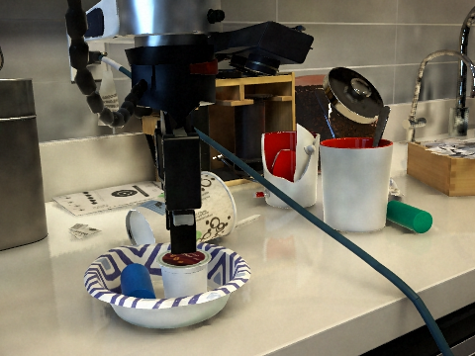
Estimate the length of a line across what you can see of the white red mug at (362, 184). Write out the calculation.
Real size: about 8.1 cm
Opposite edges: (321, 184), (388, 184)
Size in the image = 388 - 321 = 67 px
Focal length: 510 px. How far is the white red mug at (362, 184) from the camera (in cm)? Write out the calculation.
Depth = focal length * real size / size in the image = 510 * 8.1 / 67 = 61.7 cm
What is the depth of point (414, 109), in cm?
127.6
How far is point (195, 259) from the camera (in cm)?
45.6
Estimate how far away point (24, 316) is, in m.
0.465
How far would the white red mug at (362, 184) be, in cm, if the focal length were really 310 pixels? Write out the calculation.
Depth = focal length * real size / size in the image = 310 * 8.1 / 67 = 37.5 cm
